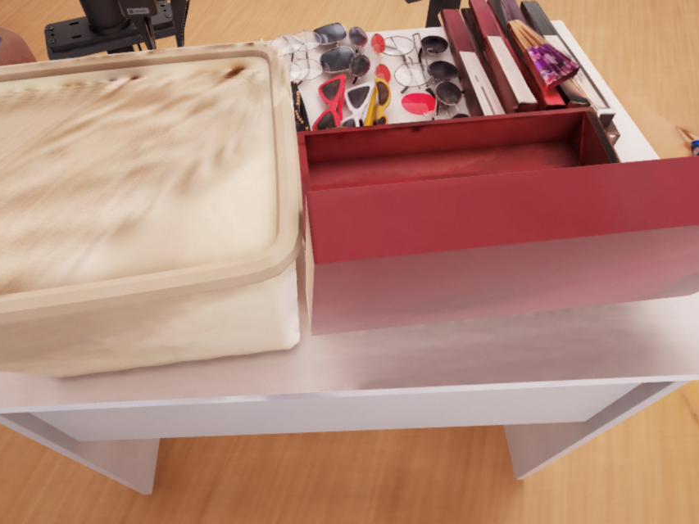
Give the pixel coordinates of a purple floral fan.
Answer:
(550, 57)

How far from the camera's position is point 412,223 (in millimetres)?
285

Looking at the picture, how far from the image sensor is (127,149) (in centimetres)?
33.2

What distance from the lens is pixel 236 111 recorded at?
13.96 inches

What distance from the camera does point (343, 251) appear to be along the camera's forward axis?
0.907 feet

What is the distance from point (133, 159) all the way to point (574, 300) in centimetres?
39.3

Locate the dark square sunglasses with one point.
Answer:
[341, 56]

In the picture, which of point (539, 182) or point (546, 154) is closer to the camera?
point (539, 182)

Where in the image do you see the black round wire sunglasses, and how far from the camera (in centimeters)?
[435, 68], 76.0 centimeters

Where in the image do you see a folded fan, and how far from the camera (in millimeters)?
[516, 83], 682 millimeters

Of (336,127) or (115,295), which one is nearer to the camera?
(115,295)

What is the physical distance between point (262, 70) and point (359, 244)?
0.615 feet

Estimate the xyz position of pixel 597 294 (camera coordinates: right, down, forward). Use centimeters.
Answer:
(22.0, 2.9, 45.1)

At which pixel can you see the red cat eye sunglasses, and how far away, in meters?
(325, 89), 0.732 meters

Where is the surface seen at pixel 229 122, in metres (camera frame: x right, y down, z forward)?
(-0.086, -0.099, 0.348)

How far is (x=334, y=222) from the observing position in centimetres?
28.2

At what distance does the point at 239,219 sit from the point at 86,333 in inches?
5.95

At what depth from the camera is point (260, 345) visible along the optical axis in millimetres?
481

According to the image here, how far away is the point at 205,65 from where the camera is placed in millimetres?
384

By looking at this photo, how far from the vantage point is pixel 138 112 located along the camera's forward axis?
352mm

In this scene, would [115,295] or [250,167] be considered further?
[250,167]

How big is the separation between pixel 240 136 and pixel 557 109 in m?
0.474

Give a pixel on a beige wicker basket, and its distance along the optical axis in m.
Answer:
(97, 251), 0.286 m
